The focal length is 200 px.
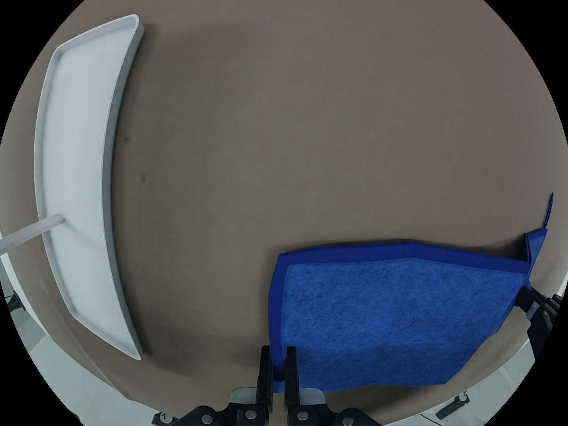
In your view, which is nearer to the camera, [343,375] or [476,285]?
[476,285]

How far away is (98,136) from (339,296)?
0.472 ft

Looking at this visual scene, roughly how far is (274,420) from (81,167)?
33.8 centimetres

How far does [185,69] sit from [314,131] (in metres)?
0.06

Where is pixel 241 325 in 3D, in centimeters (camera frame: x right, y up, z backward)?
(-2.4, -6.4, -10.1)

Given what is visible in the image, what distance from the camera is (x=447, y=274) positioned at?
0.07 meters

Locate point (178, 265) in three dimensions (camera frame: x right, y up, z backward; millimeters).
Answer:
(-53, -27, -89)

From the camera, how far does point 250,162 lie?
7.5 cm

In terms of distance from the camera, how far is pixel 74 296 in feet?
0.34

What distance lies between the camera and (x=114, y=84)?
0.05 metres

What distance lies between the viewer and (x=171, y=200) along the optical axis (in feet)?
0.26

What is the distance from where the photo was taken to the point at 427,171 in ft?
0.24

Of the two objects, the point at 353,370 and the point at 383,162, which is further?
the point at 353,370

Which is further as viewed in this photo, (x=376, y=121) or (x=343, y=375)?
(x=343, y=375)

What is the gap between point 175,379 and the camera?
0.444ft

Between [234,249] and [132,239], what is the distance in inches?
2.36

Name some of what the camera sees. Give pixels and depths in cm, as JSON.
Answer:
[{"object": "blue towel", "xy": [418, 295], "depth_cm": 8.0}, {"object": "white towel rack", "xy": [71, 143], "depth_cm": 6.6}]

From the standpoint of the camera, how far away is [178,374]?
0.13 m
